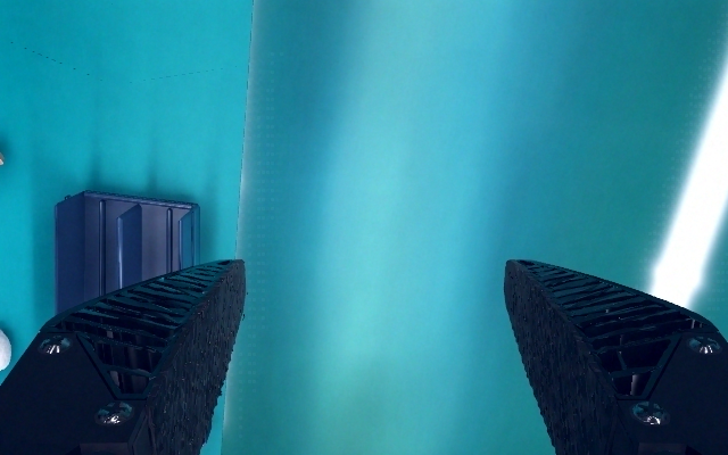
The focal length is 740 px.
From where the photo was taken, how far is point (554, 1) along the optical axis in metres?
0.224

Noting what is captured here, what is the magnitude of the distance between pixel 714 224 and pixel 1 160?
0.787 ft

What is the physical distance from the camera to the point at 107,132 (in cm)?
24.3

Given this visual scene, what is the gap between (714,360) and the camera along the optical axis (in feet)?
0.399

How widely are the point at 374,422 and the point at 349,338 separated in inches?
1.55

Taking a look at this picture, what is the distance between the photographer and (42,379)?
0.382 feet

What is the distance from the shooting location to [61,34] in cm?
23.0

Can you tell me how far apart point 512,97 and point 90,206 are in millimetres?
146

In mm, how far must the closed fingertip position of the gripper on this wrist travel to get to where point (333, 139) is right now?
71

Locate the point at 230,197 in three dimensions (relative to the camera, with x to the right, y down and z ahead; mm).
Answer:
(-46, -10, 251)

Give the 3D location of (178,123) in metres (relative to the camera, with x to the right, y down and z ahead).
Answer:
(-0.061, -0.034, 0.241)

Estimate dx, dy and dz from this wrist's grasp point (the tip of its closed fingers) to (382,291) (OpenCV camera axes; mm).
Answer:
(4, 14, 80)

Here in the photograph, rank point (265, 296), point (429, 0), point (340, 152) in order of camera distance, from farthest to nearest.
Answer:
point (265, 296), point (340, 152), point (429, 0)

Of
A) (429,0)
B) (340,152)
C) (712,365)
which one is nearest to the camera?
(712,365)

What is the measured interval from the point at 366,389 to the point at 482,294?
0.059m

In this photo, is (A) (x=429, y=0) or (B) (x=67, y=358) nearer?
(B) (x=67, y=358)

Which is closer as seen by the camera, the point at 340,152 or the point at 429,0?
the point at 429,0

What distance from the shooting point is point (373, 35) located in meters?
0.229

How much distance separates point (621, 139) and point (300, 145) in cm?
10.5

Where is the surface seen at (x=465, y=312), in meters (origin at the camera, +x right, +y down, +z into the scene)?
(0.037, 0.031, 0.267)

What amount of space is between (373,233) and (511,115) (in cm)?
6.1

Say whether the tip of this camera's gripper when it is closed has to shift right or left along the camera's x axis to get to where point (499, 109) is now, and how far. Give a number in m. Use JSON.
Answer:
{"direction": "right", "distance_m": 0.041}

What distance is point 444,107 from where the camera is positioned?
0.780ft

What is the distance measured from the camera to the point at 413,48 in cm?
23.0

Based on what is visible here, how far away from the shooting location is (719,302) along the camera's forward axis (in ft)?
0.863

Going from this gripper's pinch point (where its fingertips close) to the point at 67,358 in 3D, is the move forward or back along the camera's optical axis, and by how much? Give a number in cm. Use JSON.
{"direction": "back", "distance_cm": 6.3}
